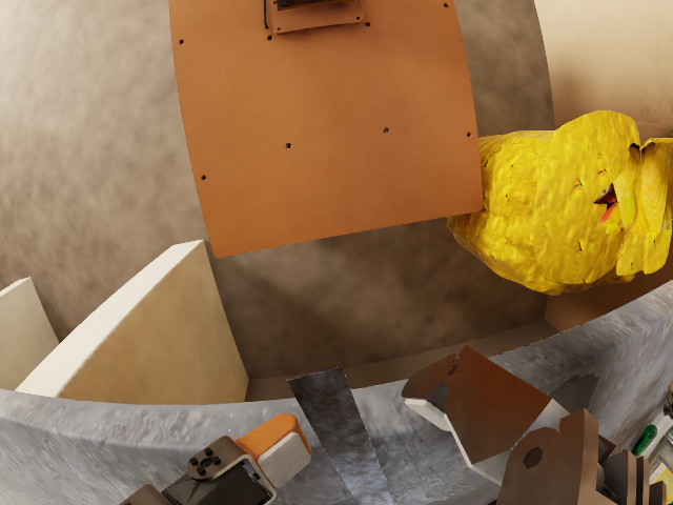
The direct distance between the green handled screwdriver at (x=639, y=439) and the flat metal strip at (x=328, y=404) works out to 49.3 cm.
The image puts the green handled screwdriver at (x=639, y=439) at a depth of 24.1 cm.
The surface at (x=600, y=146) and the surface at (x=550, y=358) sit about 47.8 cm from each other.
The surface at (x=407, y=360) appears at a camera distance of 109.8 cm.
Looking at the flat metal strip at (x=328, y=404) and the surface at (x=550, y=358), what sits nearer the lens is the flat metal strip at (x=328, y=404).
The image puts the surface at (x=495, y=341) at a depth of 109.1 cm.
